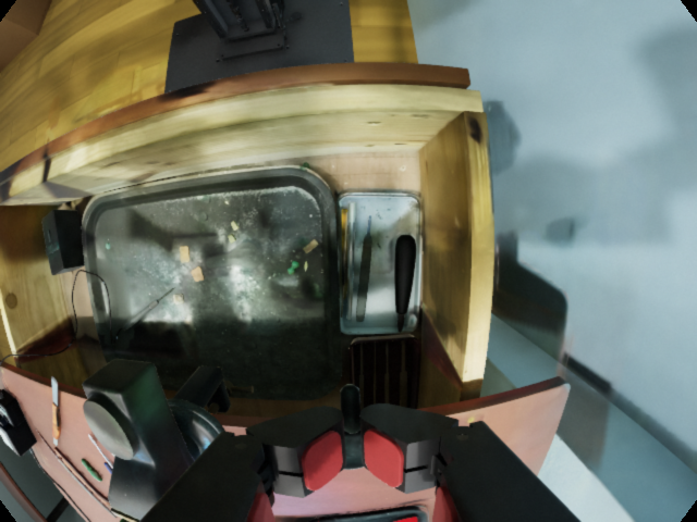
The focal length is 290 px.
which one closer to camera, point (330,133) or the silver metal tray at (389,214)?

It's point (330,133).

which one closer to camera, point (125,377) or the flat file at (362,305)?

It's point (125,377).

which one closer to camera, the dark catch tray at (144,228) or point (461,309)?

It's point (461,309).

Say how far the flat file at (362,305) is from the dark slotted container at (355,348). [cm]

Just about 6.6 centimetres.

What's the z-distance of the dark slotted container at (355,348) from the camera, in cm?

I'd say 39.5 centimetres.

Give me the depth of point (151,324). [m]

Maybe 0.380 metres.

